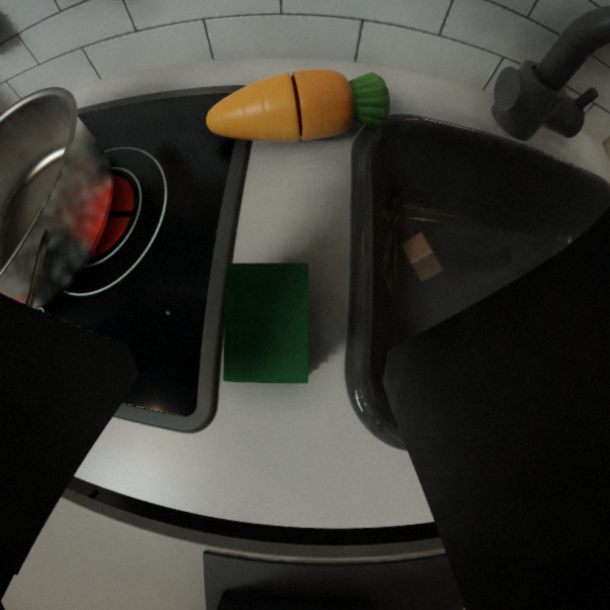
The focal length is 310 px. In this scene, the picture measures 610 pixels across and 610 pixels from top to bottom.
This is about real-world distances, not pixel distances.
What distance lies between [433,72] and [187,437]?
0.26 metres

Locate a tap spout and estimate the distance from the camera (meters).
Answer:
(550, 67), 0.100 meters

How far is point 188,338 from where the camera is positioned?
0.13m

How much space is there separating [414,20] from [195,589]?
1.636ft

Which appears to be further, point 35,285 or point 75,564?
point 75,564

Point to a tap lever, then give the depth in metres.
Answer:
(584, 100), 0.111 metres

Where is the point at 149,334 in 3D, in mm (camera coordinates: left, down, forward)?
(70, 14, 129)

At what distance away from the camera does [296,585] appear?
209 millimetres

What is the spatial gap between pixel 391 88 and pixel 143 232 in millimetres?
172

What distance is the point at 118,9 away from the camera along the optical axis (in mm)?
106

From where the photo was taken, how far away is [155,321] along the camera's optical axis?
13.0 centimetres

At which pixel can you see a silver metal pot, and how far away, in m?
(12, 194), 0.138 m

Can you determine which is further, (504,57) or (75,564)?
(75,564)

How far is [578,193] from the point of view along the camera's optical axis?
0.544 feet

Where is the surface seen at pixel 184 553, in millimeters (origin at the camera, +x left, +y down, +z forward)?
(114, 240, 218)

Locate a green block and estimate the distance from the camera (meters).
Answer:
[274, 338], 0.096 meters

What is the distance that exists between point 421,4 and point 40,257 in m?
0.23

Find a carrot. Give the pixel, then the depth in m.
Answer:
(235,118), 0.124 m

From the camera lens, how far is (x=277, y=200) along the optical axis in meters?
0.14

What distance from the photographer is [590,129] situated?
15.8 cm

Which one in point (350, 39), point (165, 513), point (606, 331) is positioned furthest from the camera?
point (165, 513)

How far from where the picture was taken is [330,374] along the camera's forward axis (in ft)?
0.43
